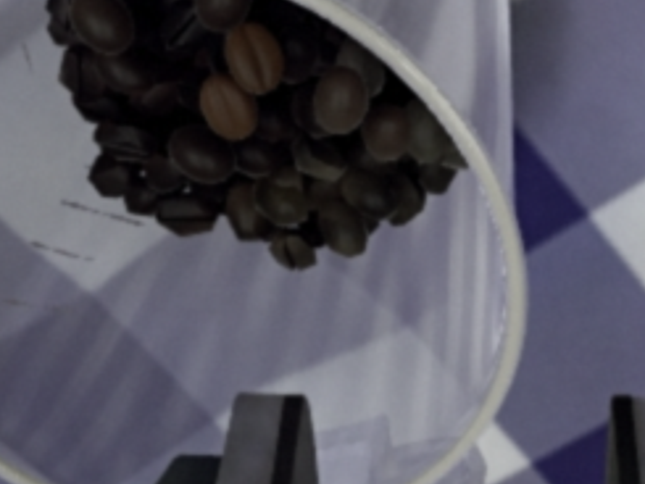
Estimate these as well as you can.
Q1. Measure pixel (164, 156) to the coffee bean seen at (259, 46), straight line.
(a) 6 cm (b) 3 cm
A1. b

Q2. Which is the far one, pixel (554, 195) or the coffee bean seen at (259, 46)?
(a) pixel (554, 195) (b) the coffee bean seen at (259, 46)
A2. a

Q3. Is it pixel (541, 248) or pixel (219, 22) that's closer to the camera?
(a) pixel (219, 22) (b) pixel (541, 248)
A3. a

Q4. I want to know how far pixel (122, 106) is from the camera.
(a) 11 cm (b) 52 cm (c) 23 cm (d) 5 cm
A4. c

